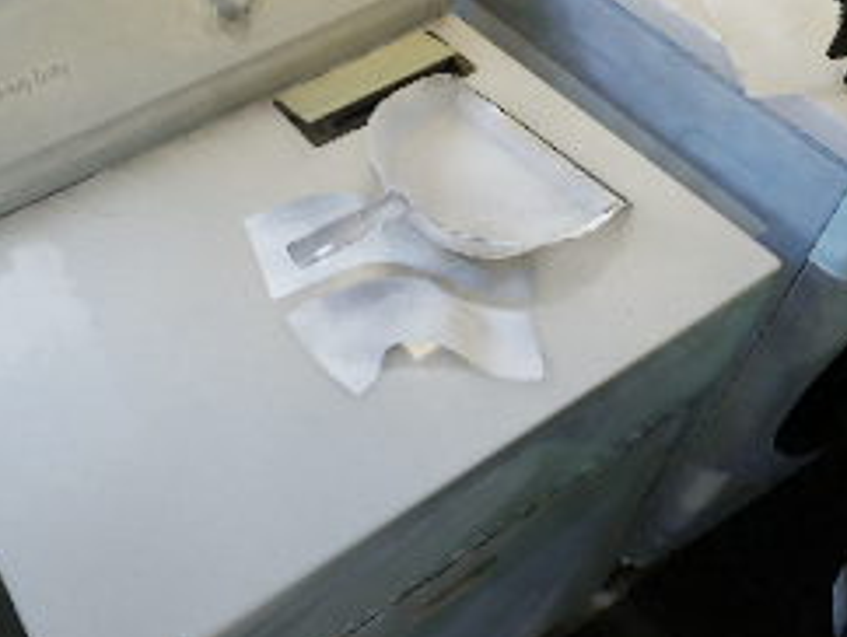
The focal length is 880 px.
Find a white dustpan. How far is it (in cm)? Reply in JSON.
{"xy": [428, 124], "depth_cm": 95.3}
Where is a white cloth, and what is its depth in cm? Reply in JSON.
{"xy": [393, 306], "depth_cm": 80.0}
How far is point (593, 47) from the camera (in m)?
1.045
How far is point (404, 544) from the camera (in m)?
0.757
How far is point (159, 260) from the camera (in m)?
0.868
